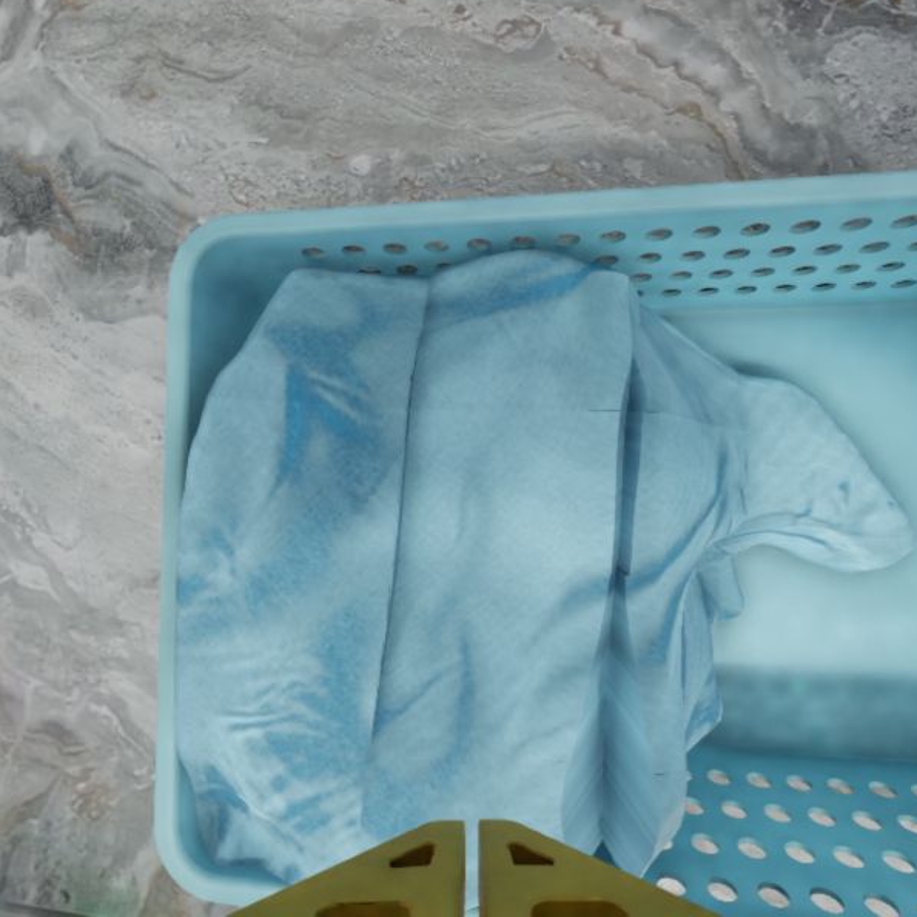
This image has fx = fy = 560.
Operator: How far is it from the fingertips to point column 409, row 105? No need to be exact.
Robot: About 28 centimeters
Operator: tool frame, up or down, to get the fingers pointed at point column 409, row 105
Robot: Up
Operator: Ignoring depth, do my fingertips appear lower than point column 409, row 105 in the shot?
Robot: Yes
